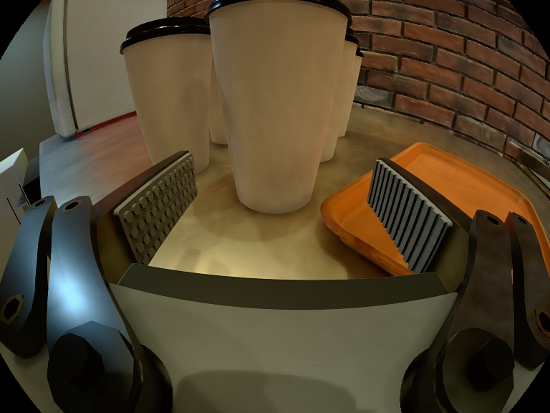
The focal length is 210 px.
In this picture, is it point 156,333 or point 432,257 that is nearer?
point 156,333

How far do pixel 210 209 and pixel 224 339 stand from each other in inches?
5.49

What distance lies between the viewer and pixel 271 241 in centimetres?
12.7

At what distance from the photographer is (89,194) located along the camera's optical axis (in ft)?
0.553

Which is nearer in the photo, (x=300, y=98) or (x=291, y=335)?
(x=291, y=335)

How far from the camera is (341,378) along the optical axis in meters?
0.016

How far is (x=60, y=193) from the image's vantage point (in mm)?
170

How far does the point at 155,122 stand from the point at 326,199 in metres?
0.150

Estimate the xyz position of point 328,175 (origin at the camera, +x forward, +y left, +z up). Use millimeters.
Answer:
(201, -51, 30)

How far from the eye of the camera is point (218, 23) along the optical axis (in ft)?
0.265

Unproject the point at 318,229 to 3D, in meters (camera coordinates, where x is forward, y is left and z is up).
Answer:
(0.138, -0.028, -0.015)

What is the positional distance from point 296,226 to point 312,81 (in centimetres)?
8.9

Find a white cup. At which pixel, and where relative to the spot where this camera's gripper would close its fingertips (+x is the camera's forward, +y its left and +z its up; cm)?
(277, 46), offset (-2.6, 0.3, 5.4)

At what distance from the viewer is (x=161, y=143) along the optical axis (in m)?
0.164

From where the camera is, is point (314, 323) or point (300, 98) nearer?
point (314, 323)

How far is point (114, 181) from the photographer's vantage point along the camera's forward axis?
191 mm

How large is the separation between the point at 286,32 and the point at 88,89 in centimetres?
72.3

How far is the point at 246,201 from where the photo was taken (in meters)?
0.152
